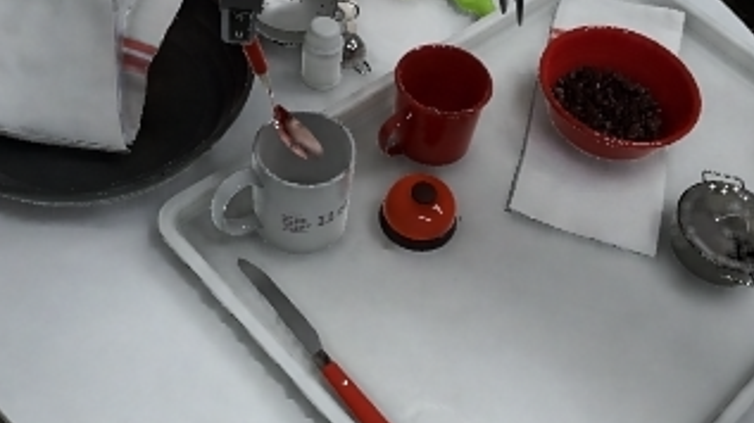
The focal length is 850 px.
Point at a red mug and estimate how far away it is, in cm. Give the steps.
Location: (434, 131)
Opposite edges: (422, 163), (453, 45)
Apparent size = √((453 − 422)² + (163 − 45)²) = 122 px
Actual size ≈ 11.5 cm
Depth = focal length × actual size / apparent size = 850 × 11.5 / 122 = 80.1 cm
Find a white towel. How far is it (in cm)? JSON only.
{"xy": [91, 51], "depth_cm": 73.6}
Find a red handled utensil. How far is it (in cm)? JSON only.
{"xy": [258, 62], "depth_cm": 58.7}
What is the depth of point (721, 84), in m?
0.940
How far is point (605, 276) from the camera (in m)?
0.763
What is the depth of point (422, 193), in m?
0.732
